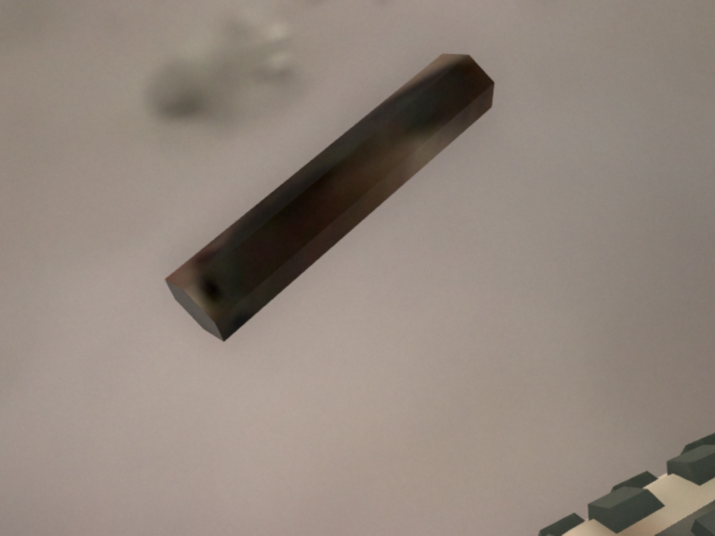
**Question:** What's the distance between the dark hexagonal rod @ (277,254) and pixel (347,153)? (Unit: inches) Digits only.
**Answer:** 1

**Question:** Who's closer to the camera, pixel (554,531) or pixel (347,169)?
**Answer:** pixel (554,531)

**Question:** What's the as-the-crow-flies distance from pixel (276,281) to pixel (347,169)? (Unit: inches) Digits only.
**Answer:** 1

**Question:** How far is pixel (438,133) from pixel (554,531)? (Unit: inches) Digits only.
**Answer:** 3

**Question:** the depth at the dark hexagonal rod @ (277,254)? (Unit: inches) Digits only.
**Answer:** 5

